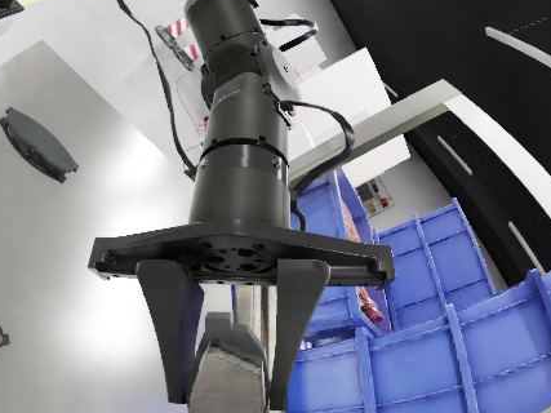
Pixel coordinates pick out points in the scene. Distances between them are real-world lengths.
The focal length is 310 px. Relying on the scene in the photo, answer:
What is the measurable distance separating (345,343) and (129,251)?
0.471 m

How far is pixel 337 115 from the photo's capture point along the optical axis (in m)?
0.153

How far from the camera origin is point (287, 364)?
0.390 ft

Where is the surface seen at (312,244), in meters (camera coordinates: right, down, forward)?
(0.017, 0.018, 0.142)

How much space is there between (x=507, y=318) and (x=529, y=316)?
0.131ft

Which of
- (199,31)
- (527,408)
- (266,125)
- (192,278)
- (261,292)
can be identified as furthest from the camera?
(261,292)

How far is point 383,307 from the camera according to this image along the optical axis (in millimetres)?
807

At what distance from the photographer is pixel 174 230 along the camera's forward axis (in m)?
0.140

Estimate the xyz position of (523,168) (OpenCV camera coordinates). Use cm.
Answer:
(39.5, -6.8, 38.1)

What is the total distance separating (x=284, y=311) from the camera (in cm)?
12.7

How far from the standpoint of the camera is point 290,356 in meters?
0.120

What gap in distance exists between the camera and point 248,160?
160 mm

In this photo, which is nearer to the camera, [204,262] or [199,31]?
[204,262]

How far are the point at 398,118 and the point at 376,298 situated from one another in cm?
51.2

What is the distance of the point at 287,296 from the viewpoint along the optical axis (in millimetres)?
128

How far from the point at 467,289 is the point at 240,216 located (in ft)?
3.128

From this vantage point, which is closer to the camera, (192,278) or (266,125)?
(192,278)
